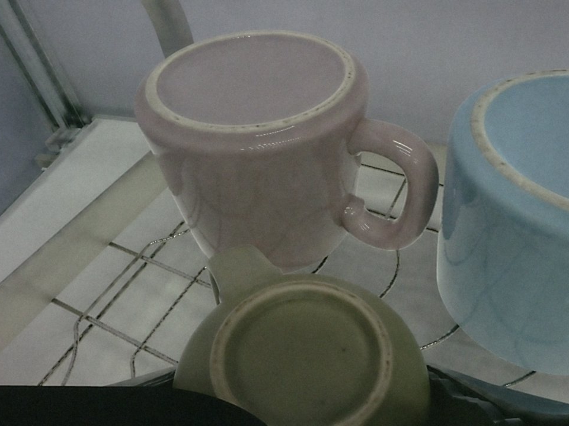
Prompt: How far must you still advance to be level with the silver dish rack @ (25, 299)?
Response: 7.4 centimetres

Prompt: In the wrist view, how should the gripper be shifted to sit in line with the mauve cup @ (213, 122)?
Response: 3.8 centimetres to the left, 4.2 centimetres up

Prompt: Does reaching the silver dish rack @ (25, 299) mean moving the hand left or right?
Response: Left

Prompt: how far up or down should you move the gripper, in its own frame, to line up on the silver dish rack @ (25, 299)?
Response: 4.4 centimetres down

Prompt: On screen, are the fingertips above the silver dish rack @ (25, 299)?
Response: No

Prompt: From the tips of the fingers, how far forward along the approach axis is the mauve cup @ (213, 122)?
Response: 7.8 centimetres

